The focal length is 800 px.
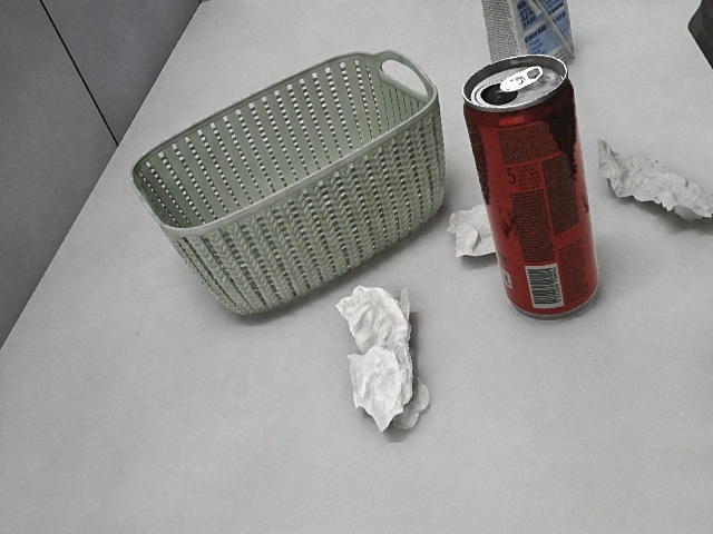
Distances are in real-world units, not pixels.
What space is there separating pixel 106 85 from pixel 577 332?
1.993ft

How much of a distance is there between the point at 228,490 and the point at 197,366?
11.3 centimetres

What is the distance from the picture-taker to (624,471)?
1.268 feet

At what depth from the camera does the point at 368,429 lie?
0.453 metres

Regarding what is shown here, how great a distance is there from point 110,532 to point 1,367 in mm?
214

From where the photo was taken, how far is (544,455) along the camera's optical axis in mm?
406

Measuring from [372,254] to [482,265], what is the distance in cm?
7.9

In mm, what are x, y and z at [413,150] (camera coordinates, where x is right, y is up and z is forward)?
(38, 78, 533)

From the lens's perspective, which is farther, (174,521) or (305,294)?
(305,294)

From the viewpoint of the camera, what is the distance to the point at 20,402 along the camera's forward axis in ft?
1.851

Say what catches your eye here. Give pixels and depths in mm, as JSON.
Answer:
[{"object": "green basket", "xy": [290, 221], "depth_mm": 509}, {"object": "red cola can", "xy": [528, 213], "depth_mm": 425}, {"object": "large crumpled white tissue", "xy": [675, 190], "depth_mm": 509}]

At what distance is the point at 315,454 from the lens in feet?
1.476

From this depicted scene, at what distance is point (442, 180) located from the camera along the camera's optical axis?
573mm

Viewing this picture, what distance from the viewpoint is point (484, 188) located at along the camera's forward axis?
438 mm

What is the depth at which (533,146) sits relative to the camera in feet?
1.312

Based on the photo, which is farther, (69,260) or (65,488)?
(69,260)

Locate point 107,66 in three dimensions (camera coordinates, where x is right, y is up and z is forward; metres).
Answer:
(-0.271, 0.219, 0.868)

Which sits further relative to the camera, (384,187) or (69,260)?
(69,260)
